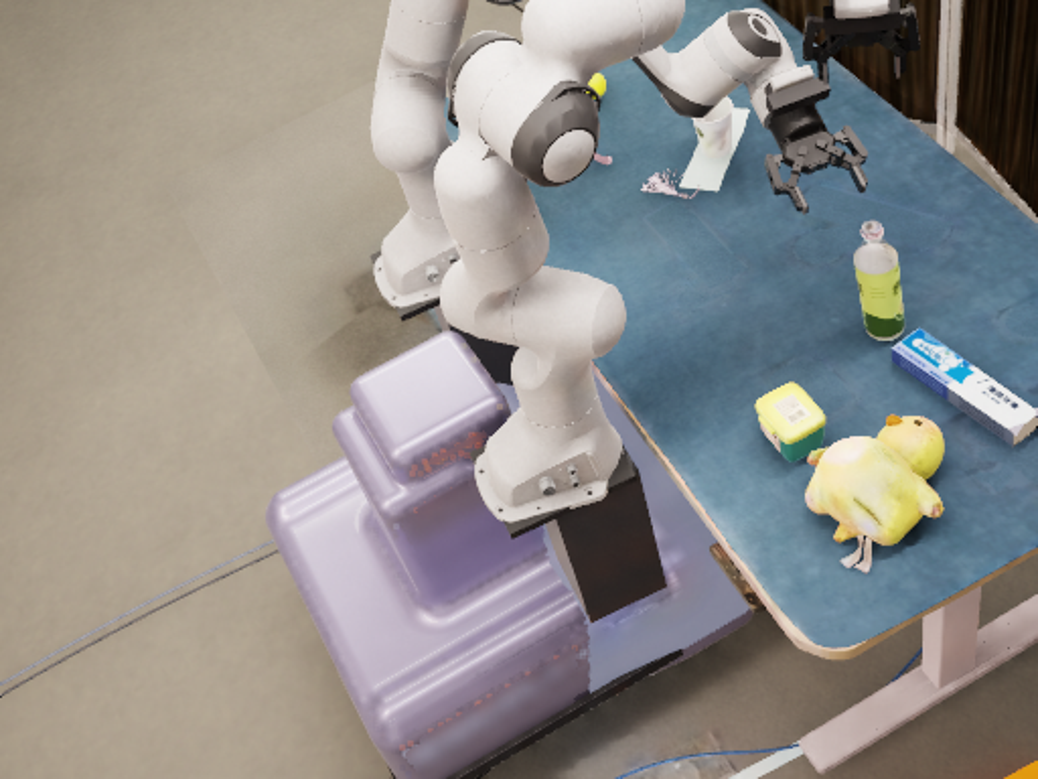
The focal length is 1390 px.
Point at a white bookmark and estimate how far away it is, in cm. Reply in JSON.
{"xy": [696, 173], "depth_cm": 241.1}
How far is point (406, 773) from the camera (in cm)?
234.4
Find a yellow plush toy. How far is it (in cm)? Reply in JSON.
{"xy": [864, 502], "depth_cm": 183.3}
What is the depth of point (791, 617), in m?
1.839
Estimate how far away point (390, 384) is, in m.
2.210
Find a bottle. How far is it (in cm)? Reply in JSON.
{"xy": [878, 270], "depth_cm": 198.0}
